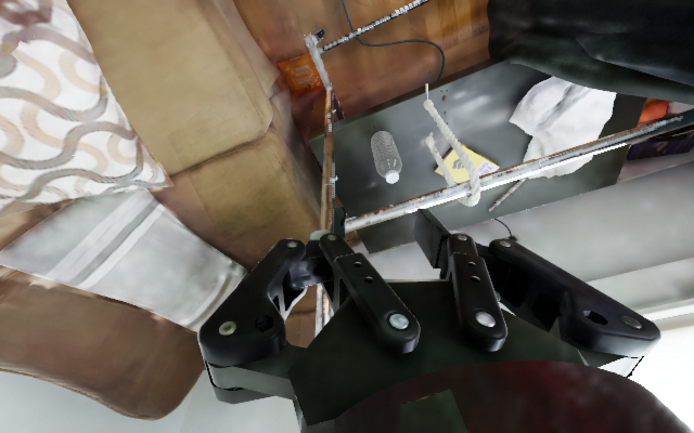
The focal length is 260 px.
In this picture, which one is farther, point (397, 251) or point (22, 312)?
point (397, 251)

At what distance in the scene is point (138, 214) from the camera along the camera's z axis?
78.7cm

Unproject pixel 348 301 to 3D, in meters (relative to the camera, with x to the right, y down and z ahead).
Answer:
(0.001, 0.030, 0.092)

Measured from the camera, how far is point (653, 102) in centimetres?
117.0

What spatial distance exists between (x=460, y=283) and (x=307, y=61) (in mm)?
1104

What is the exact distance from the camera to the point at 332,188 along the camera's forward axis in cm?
48.6

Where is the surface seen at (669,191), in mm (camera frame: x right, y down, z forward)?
(1450, -115, 1162)

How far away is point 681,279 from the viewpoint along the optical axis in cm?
90.1

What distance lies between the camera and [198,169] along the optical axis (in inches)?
30.45

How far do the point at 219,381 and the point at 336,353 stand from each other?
0.04 meters

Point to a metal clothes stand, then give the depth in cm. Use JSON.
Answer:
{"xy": [632, 135], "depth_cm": 31.7}

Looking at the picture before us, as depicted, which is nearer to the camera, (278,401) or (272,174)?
(272,174)

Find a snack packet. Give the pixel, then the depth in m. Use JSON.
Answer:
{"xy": [303, 82], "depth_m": 1.024}

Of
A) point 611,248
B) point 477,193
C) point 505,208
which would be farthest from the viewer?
point 611,248

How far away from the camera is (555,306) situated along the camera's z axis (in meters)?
0.11

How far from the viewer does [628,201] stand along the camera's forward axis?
1.20 meters

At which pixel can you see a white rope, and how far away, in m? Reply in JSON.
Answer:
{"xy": [464, 199], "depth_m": 0.390}

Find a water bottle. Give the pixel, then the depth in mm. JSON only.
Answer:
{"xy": [384, 147], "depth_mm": 651}

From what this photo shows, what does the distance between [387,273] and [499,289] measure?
4.475 ft

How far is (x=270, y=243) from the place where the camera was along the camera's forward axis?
1.01 meters

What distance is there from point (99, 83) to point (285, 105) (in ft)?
1.84
